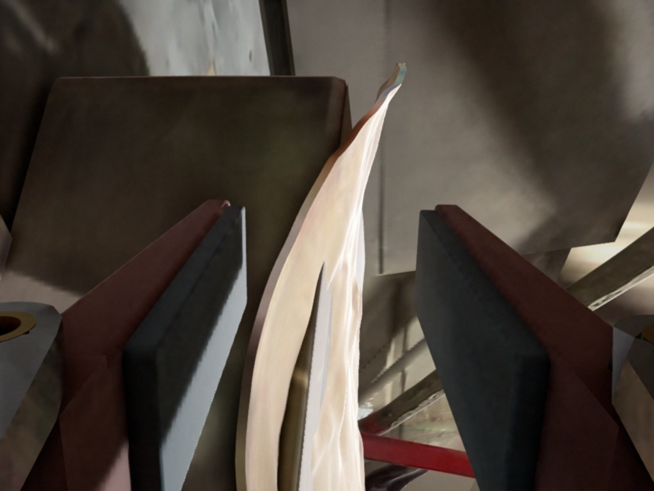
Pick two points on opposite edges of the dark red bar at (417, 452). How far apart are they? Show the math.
True size ≈ 3.6 cm
Endpoints: (415, 467), (419, 443)
Size in pixels = √((419 - 415)² + (467 - 443)²) = 24 px
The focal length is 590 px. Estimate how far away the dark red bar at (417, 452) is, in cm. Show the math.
Depth = focal length × true size / size in pixels = 590 × 3.6 / 24 = 88.5 cm
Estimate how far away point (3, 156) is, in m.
0.161
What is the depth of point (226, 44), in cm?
34.3
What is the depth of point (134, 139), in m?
0.163
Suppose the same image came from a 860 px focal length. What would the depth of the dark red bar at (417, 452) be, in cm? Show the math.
Depth = focal length × true size / size in pixels = 860 × 3.6 / 24 = 129.0 cm
